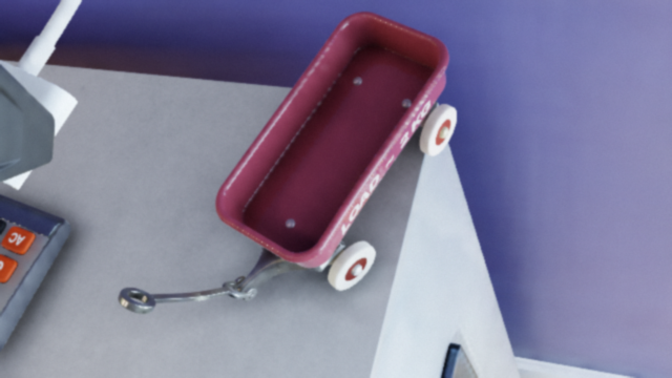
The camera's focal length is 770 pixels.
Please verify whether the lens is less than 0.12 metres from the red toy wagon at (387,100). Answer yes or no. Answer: no
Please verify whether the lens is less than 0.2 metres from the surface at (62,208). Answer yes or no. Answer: no
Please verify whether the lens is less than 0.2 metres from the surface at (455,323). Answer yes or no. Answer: no
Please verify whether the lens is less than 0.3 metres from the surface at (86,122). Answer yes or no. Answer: no
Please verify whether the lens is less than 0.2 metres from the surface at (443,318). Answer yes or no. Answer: no
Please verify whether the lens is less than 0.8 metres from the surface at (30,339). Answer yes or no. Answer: yes
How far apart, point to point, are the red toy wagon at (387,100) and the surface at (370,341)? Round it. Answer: 0.09 metres or so.
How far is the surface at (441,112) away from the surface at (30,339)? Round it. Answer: I get 0.20 metres.
